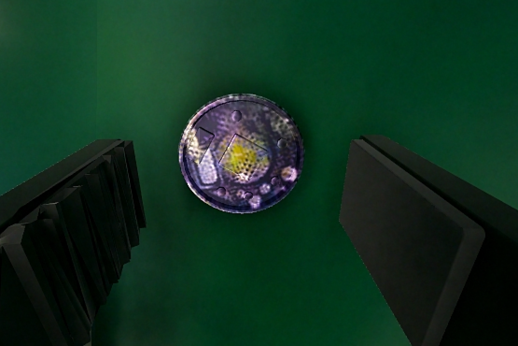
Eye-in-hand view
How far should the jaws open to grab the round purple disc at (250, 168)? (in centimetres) 4.3 centimetres
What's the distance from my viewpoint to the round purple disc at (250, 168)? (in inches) 3.9 inches
